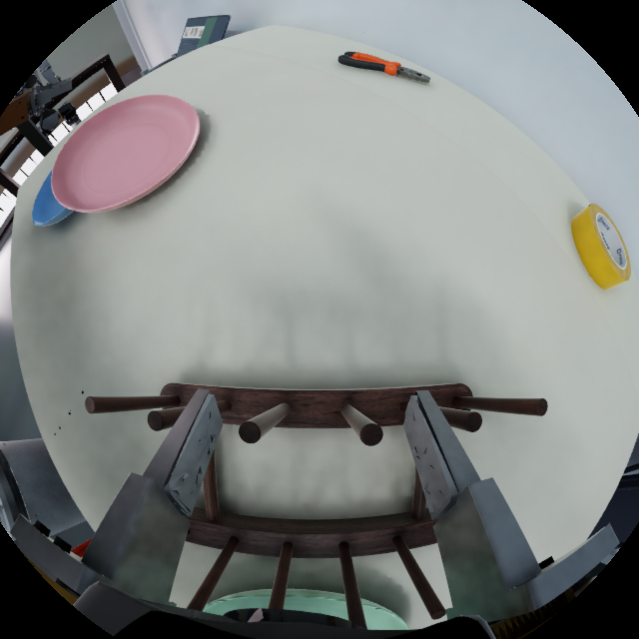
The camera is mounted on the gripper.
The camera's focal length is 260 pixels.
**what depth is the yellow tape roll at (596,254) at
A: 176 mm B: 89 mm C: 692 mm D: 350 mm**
A

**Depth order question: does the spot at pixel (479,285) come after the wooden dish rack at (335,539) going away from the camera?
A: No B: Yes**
B

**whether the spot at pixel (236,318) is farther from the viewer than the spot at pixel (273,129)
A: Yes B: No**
B

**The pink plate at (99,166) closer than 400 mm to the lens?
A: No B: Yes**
B

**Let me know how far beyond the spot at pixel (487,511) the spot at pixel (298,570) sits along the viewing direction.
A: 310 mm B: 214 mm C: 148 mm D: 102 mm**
D

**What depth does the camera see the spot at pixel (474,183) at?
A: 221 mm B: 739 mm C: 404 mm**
A

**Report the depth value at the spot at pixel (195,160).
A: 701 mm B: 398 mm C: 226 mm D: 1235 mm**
C

